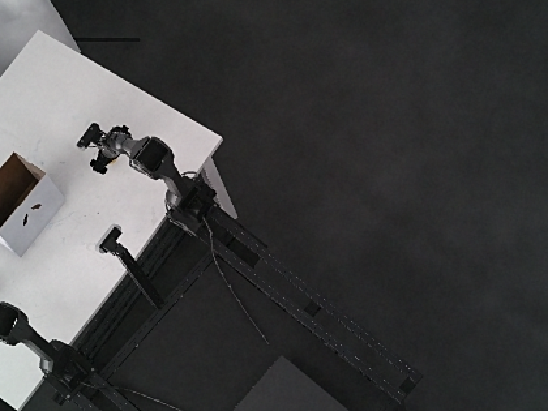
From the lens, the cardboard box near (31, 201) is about 4.42 m away.
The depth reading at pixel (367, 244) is 5.23 m.
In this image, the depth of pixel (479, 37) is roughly 5.43 m.
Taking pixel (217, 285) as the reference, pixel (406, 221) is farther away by 0.76 m.
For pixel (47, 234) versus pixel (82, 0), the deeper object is pixel (82, 0).
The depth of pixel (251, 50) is 5.52 m.
